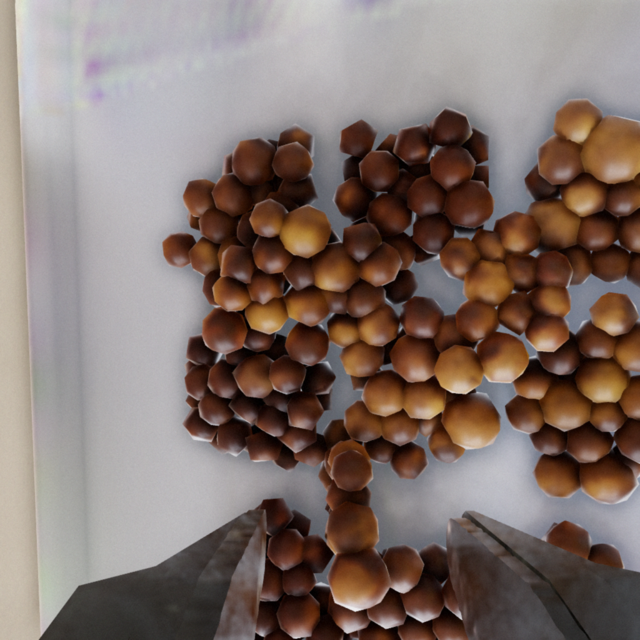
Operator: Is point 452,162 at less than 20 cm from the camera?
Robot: yes
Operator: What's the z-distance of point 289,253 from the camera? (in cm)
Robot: 10.3
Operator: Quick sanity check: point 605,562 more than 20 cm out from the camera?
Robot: no
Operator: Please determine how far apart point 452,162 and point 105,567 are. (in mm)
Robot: 100
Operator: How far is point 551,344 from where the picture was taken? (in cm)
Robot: 9.7
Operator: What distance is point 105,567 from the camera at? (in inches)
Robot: 5.3
